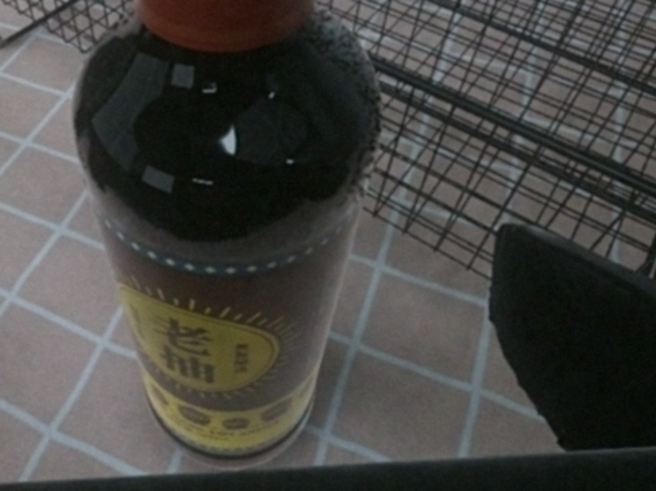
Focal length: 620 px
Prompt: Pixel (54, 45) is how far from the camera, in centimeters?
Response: roughly 33.7 cm

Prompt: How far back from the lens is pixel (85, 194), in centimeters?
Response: roughly 28.4 cm

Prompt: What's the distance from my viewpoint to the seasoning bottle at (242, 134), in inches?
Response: roughly 3.7 in

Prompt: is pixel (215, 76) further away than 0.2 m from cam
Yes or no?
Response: no

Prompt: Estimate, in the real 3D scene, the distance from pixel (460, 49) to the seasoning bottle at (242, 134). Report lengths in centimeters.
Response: roughly 30.6 cm

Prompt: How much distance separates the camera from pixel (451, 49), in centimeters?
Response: roughly 36.9 cm

